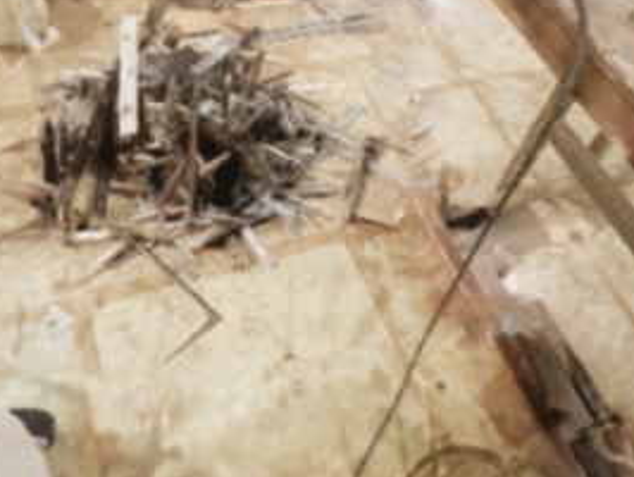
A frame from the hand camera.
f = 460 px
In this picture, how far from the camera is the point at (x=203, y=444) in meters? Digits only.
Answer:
0.882
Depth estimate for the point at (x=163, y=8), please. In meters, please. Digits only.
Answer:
1.262
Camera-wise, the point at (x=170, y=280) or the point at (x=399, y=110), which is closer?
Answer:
point at (x=170, y=280)
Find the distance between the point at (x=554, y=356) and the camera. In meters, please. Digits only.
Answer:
0.961
